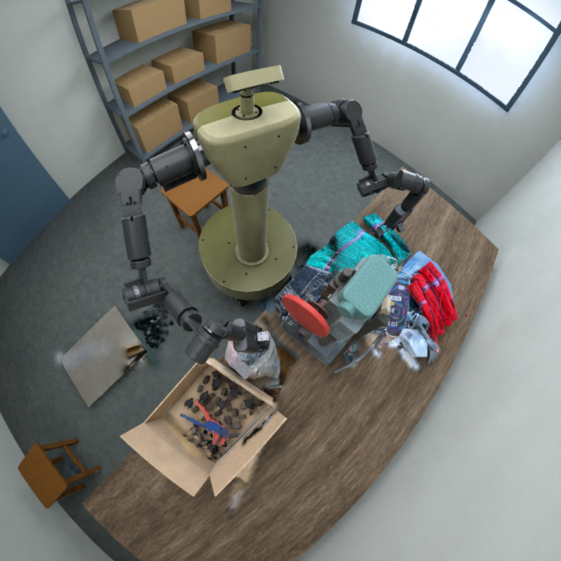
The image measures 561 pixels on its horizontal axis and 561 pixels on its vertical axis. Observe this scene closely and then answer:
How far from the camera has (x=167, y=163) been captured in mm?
702

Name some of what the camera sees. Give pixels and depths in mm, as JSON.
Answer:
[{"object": "flat square board", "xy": [91, 372], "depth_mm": 1518}, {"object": "teal grey press machine", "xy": [358, 305], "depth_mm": 634}, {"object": "wooden stool", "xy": [36, 477], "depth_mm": 879}]

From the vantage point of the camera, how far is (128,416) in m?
1.488

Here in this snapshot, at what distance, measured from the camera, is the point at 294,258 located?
5.180ft

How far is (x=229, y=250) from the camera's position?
1571 mm

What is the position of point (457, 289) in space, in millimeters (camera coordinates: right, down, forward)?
(873, 45, 1185)

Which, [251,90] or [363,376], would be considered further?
[363,376]

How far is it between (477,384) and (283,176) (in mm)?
2021

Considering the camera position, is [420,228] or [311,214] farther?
[311,214]

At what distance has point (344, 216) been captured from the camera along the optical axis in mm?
2122

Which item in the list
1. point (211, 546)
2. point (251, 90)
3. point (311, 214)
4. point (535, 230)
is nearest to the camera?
point (251, 90)

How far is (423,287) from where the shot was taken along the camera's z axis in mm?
1070

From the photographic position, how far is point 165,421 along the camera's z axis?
894 mm

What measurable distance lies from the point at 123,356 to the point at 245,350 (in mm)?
1287

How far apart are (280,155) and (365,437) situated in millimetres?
1065

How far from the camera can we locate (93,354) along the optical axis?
1.563m

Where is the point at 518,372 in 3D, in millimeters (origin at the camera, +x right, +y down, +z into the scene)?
(808, 314, 668)

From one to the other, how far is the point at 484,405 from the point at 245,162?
1141 mm
